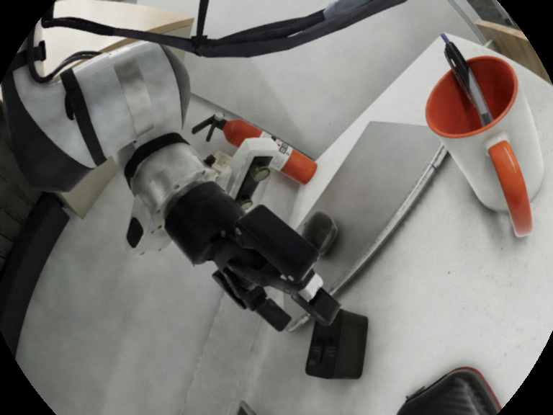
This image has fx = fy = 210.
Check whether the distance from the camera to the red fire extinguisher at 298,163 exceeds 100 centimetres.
No

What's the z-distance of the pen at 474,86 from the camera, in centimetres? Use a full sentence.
The distance from the camera to the pen at 474,86 is 8.3 centimetres.

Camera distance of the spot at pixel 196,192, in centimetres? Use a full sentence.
The depth of the spot at pixel 196,192 is 17.4 centimetres.

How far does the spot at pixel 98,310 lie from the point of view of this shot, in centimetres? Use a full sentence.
The z-distance from the camera to the spot at pixel 98,310 is 29.3 centimetres.

